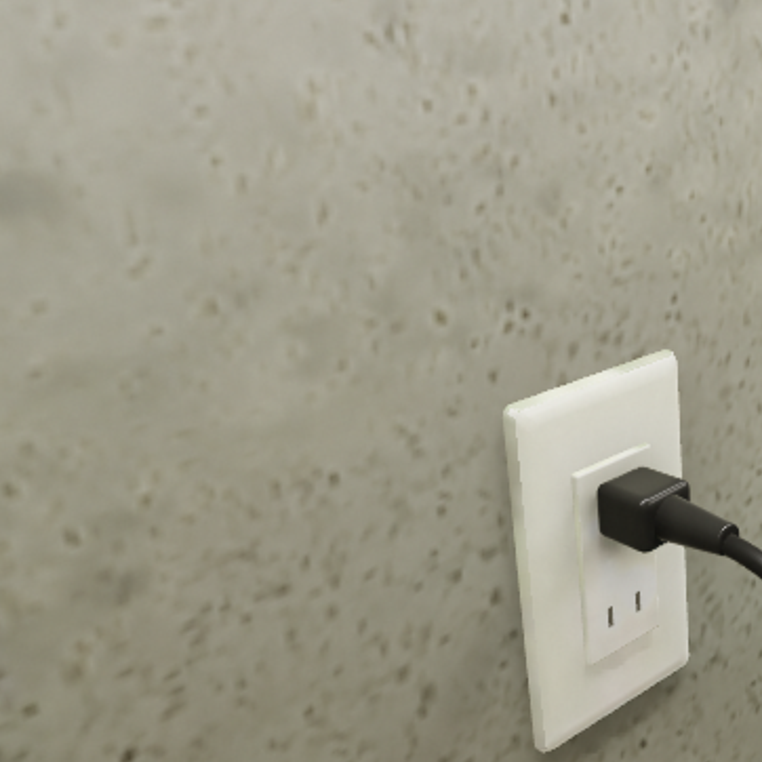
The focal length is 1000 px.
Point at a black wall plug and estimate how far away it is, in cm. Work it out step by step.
Location: (668, 510)
Edge pixels: (655, 548), (679, 478)
Size in the image = √((679 - 655)² + (548 - 478)²) = 74 px
Actual size ≈ 2.2 cm
Depth = focal length · actual size / size in the image = 1000 · 2.2 / 74 = 29.7 cm
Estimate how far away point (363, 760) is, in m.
0.28
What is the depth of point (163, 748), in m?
0.24
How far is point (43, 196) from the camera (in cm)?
19.8
